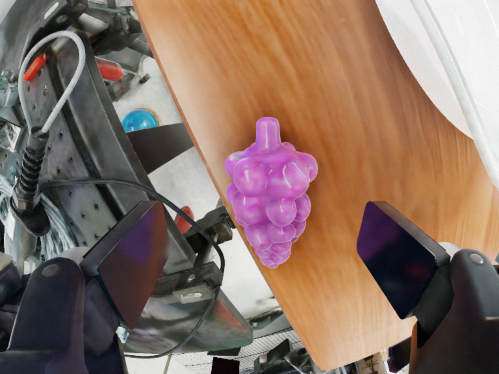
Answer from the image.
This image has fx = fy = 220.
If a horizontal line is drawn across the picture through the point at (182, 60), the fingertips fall below it.
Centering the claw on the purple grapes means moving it 0.1 centimetres right and 1.6 centimetres up.
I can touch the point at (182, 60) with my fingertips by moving 4.2 centimetres left, 7.0 centimetres up and 4.5 centimetres forward.
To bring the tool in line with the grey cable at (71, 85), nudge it left.
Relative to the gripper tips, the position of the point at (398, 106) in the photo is higher.
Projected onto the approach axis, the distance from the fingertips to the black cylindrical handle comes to 3.3 centimetres.
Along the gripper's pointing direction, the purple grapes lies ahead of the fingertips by 0.5 centimetres.
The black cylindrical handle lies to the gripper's left.
